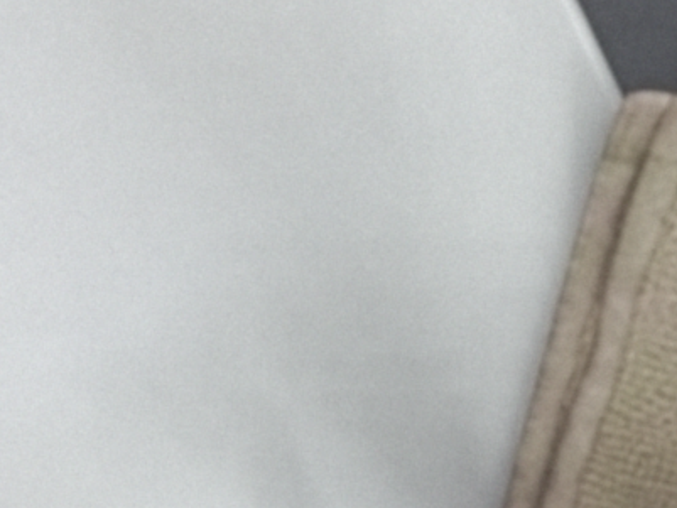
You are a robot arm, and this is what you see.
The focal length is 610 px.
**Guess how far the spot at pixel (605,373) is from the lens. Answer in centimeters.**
12.7

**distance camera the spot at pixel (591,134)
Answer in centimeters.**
12.3

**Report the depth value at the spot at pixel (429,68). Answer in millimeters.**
133

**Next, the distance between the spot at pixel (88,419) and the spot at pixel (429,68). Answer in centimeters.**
13.3

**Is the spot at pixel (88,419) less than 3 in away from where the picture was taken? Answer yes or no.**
No

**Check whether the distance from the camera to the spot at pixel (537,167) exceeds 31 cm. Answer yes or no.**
No

